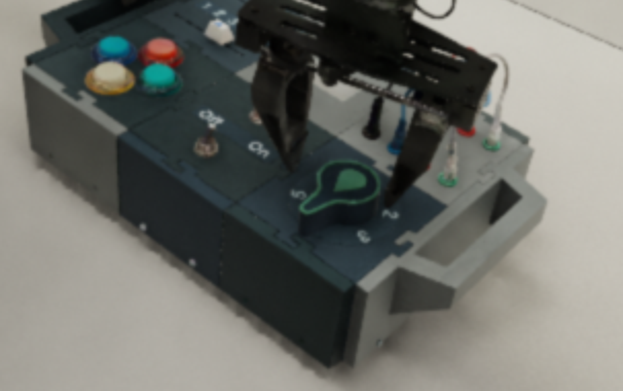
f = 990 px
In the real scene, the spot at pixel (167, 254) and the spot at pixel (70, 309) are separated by 79 mm, point to point.
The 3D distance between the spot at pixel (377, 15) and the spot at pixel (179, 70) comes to 246 mm.
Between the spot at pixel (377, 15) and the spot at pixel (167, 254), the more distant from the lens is the spot at pixel (167, 254).
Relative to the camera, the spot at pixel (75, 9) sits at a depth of 794 mm.
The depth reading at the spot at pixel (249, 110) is 723 mm.
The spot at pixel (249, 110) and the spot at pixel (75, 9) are 177 mm apart.
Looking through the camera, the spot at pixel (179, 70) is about 749 mm away.
